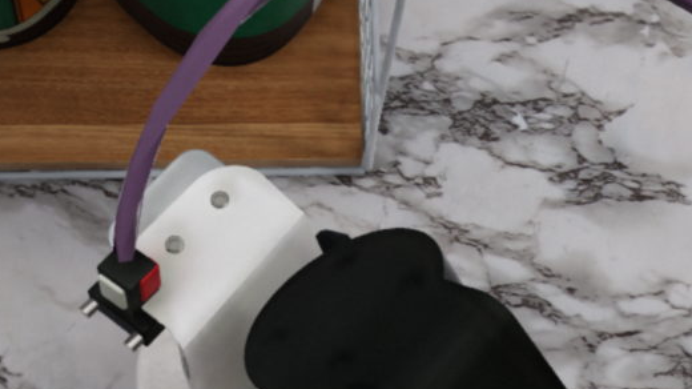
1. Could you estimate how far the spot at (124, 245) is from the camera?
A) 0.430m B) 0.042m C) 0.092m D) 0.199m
A) 0.430m
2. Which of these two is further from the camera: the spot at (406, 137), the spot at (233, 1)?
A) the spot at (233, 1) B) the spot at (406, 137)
B) the spot at (406, 137)
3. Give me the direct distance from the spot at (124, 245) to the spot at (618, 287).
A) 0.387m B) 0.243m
A) 0.387m
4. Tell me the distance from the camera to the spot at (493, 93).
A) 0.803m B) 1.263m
A) 0.803m
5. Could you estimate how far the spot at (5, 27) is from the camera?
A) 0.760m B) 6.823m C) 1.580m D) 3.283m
A) 0.760m
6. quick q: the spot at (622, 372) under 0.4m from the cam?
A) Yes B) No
B) No
